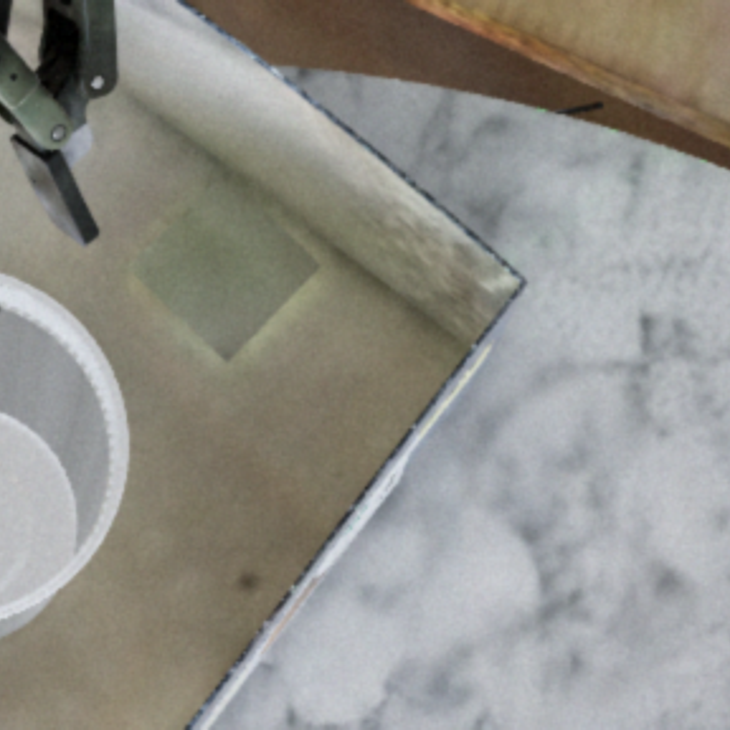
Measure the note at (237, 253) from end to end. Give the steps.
Actual size ~ 4.9 cm
Opposite edges: (177, 314), (273, 218)
Size in pixels = sqrt((273 - 177)**2 + (314 - 218)**2) = 136 px
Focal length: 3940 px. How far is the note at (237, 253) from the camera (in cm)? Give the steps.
Distance = focal length * actual size / size in pixels = 3940 * 4.9 / 136 = 142.0 cm
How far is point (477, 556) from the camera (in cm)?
137.9
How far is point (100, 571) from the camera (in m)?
1.371
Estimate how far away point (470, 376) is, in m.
1.331
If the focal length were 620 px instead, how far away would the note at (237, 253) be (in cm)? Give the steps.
Distance = focal length * actual size / size in pixels = 620 * 4.9 / 136 = 22.3 cm
